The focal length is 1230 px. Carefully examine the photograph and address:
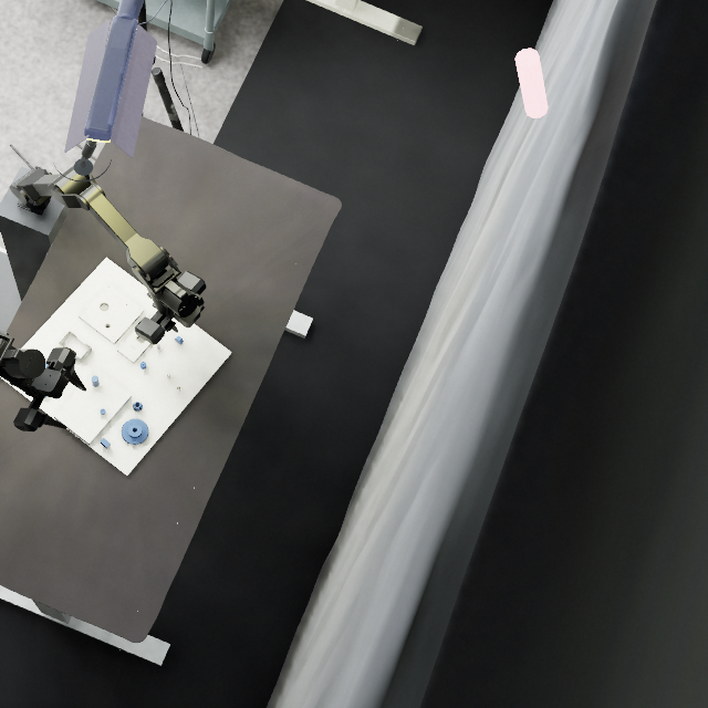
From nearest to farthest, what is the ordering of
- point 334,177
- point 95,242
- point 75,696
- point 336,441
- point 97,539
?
point 97,539 < point 95,242 < point 75,696 < point 336,441 < point 334,177

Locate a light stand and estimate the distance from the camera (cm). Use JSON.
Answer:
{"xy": [106, 95], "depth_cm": 224.9}

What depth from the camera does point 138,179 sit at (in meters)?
3.05

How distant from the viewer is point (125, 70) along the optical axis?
2318 mm

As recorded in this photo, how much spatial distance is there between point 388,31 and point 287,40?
0.35 metres

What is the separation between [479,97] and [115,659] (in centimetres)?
216.4

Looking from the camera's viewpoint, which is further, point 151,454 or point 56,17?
point 56,17

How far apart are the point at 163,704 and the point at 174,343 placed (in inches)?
43.12

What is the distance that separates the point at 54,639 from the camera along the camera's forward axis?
3.40 meters

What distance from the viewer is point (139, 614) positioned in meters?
2.71

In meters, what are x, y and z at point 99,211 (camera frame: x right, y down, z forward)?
(-0.537, -0.299, 2.595)

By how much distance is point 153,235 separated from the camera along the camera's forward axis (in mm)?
3009

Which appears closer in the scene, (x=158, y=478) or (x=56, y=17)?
(x=158, y=478)

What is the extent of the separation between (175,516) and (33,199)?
802 mm

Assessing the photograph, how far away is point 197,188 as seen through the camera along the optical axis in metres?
3.07

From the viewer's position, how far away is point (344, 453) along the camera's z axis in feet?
12.12

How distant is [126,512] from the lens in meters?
2.78

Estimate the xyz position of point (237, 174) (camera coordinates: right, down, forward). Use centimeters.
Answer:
(-29.3, -45.1, 309.5)
